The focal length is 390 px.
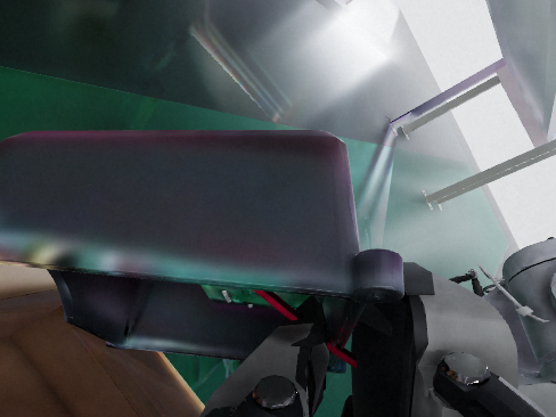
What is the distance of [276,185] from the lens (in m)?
0.078

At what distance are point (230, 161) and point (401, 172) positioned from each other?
1.335 meters

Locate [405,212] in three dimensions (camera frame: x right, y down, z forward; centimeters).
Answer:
(39.4, 1.2, 118.3)

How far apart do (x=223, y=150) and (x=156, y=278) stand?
2.9 centimetres

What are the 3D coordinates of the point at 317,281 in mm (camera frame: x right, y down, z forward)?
(7, 13, 67)

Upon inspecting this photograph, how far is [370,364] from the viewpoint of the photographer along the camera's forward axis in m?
0.094

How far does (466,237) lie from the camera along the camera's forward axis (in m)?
1.719

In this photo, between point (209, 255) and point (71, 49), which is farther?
point (71, 49)

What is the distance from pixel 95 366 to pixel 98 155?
0.239 meters

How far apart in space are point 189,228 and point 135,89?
50.6 cm

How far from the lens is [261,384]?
0.069 metres

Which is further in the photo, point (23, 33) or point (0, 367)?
point (23, 33)

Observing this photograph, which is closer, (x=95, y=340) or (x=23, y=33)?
(x=95, y=340)

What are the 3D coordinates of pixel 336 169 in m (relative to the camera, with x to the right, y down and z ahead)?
(0.012, -0.008, 0.080)

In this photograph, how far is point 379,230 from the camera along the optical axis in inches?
38.13

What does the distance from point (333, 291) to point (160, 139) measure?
0.163ft

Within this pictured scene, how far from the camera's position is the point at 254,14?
921 mm

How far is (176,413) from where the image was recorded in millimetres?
264

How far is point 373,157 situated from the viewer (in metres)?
1.162

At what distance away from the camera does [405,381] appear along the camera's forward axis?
8.1 cm

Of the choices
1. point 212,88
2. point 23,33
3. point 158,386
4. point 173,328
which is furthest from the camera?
point 212,88

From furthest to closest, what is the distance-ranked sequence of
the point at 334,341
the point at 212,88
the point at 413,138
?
the point at 413,138
the point at 212,88
the point at 334,341
